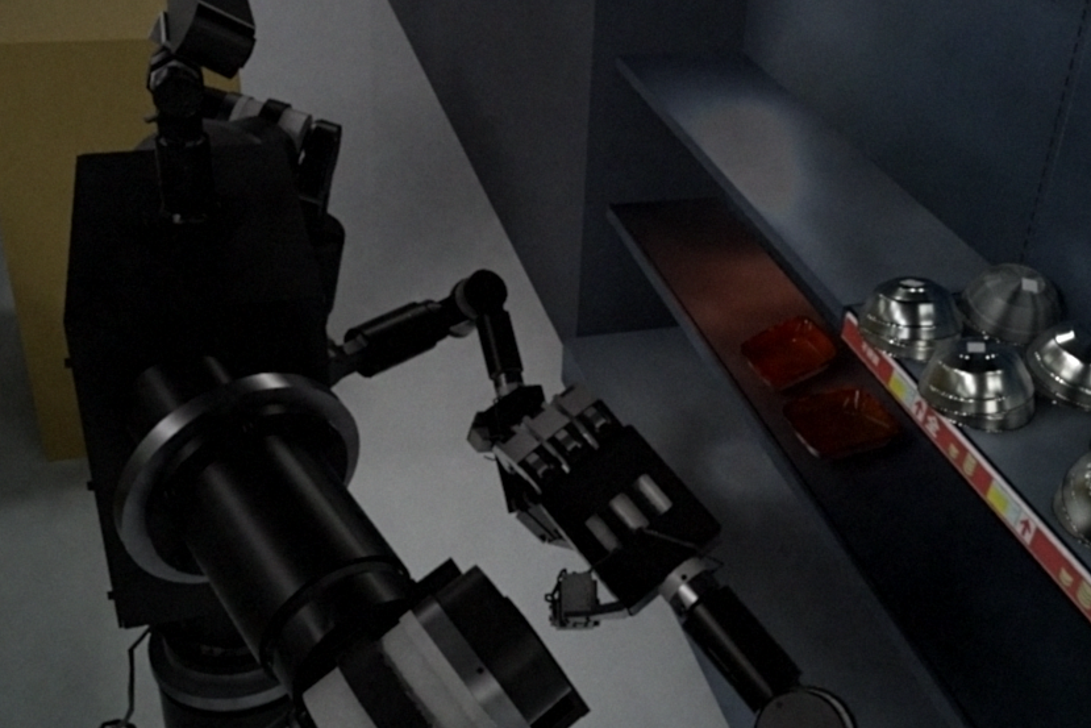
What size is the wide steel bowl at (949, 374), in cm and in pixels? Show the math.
Physical span ≈ 14.5 cm
Opposite edges: (921, 376), (1030, 376)
Span in pixels = 1030 - 921 = 109 px
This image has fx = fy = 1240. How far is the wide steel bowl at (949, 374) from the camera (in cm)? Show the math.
Depth = focal length · physical span / span in pixels = 1240 · 14.5 / 109 = 165.0 cm
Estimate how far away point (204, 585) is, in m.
0.967
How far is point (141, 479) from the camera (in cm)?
77.5
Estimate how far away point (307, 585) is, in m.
0.724
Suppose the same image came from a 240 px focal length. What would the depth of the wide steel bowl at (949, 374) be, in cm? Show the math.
Depth = focal length · physical span / span in pixels = 240 · 14.5 / 109 = 31.9 cm
